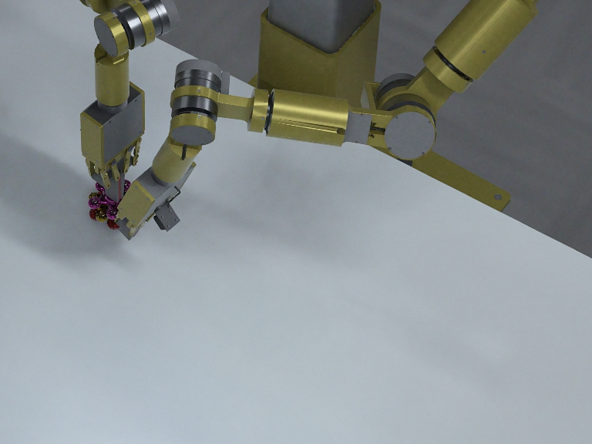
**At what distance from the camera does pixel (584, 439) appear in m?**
About 4.34 m

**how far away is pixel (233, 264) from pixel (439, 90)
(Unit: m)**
About 0.45 m

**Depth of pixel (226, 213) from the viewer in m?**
About 4.56 m

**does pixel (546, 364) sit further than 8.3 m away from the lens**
No

